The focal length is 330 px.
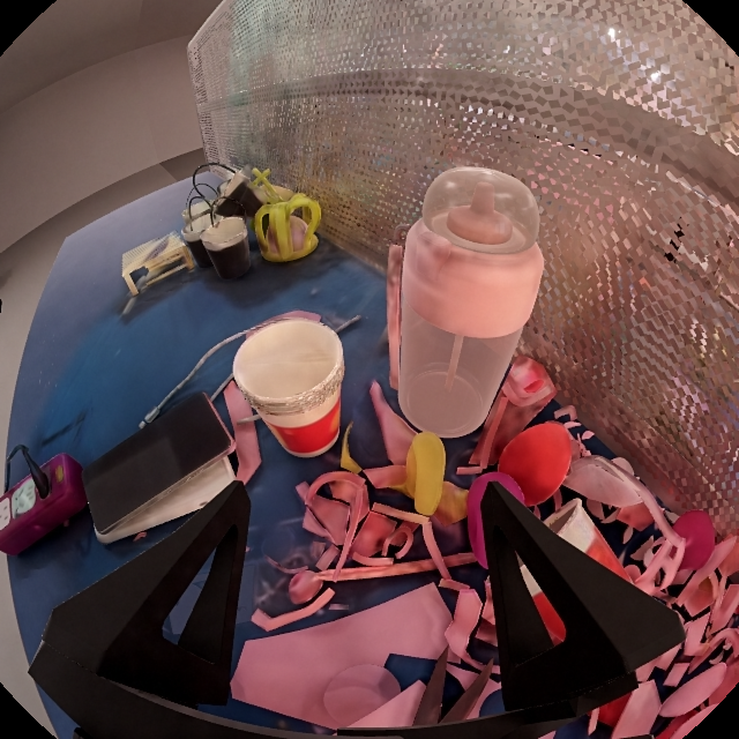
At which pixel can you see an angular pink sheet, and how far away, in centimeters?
(301, 665), 15.6 centimeters

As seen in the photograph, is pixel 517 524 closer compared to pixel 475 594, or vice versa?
pixel 517 524

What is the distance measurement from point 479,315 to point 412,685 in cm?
23.4

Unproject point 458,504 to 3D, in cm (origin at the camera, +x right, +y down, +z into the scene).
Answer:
(6.8, 10.2, 23.3)

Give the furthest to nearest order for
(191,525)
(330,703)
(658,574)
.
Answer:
(658,574) > (330,703) > (191,525)

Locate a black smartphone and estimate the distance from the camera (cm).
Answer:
[177,435], 25.1 cm

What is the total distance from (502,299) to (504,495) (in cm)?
10.7

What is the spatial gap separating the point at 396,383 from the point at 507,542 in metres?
0.20

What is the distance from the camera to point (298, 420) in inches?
8.40

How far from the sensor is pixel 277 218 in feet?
1.38

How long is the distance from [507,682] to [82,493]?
0.35 m

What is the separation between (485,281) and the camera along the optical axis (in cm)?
15.5

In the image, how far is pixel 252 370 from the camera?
23.4 cm

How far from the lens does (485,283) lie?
0.16 metres

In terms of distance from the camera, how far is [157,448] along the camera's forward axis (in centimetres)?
24.2

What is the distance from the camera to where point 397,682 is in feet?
0.48

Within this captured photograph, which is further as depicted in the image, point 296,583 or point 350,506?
point 350,506

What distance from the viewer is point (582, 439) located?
0.25m

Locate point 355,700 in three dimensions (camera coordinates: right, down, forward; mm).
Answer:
(-9, 212, 138)
